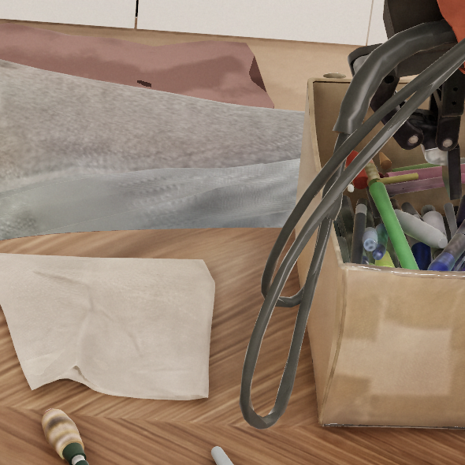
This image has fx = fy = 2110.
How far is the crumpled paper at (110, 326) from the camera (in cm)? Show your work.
Physical span: about 12.3 cm
Endpoints: (7, 323), (211, 330)
Span in pixels = sqrt((211 - 7)^2 + (330 - 323)^2) = 204 px
Distance from the camera = focal length * physical span / span in pixels = 2110 * 12.3 / 204 = 127.2 cm
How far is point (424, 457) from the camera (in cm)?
119.2
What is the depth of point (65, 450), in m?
1.174
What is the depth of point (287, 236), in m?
0.931
